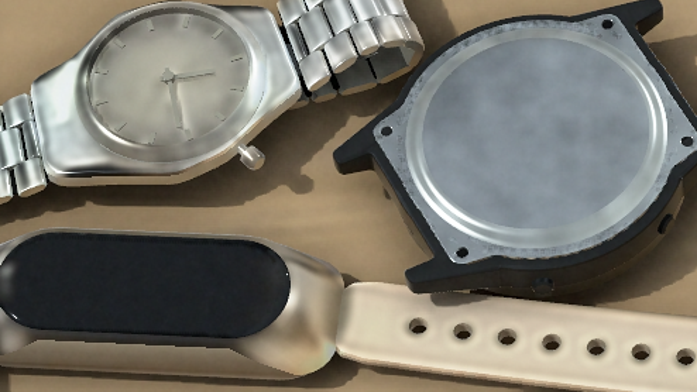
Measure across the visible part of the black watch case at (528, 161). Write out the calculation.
Real span ≈ 5.0 cm
Edge pixels: (413, 238), (666, 70)
Span in pixels = √((666 - 413)² + (238 - 70)²) = 304 px
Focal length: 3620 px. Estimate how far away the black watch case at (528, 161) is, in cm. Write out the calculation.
Distance = focal length · real span / span in pixels = 3620 · 5.0 / 304 = 59.5 cm
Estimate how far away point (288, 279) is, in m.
0.568
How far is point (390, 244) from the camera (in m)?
0.585
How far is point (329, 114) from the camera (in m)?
0.600
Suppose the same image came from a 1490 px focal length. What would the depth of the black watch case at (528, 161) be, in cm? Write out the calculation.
Distance = focal length · real span / span in pixels = 1490 · 5.0 / 304 = 24.5 cm
